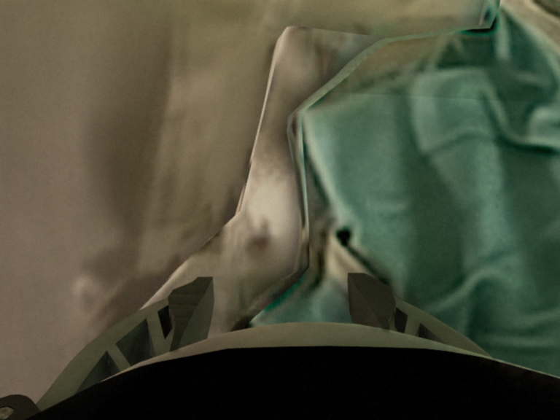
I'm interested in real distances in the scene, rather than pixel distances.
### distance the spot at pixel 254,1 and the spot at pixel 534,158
11.6 centimeters

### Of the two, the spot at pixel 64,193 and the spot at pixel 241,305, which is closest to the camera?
The spot at pixel 241,305

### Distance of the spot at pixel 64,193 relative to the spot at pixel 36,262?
2.4 centimeters

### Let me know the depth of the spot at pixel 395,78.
17.0 centimeters

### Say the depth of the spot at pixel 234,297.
15.8 centimeters

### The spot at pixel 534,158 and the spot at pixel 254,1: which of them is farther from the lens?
The spot at pixel 254,1

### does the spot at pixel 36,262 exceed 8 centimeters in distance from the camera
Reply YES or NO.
YES

